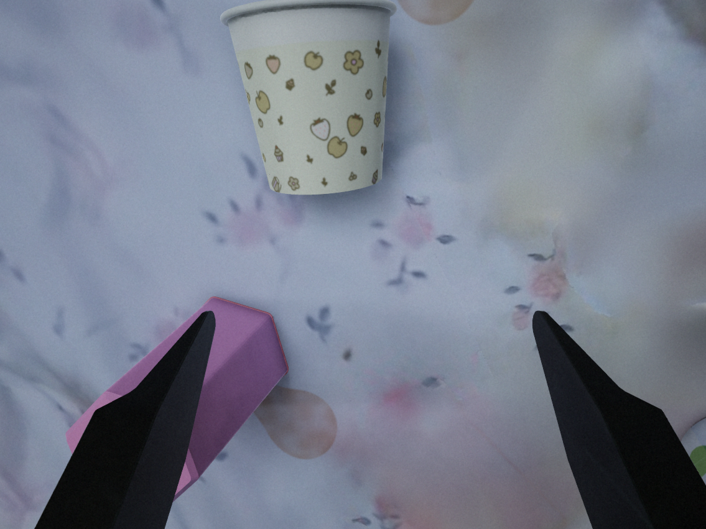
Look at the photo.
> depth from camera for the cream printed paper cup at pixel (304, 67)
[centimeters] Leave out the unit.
15.6
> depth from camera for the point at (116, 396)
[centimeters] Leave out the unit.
16.4
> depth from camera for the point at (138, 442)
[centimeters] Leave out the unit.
8.0
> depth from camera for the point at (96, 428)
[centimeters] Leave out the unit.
8.2
